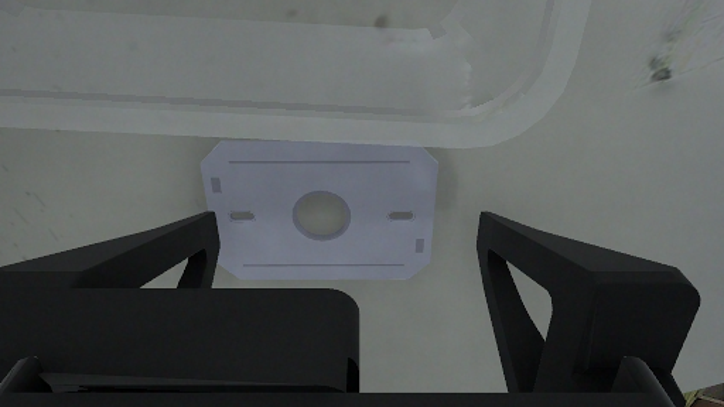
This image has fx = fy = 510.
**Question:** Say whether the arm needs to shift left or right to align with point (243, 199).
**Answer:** left

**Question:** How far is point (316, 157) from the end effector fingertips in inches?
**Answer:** 1 in

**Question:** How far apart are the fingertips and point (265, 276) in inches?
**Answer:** 2 in

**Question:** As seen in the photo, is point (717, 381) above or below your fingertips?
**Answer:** below

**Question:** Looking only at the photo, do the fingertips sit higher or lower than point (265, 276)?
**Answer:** higher

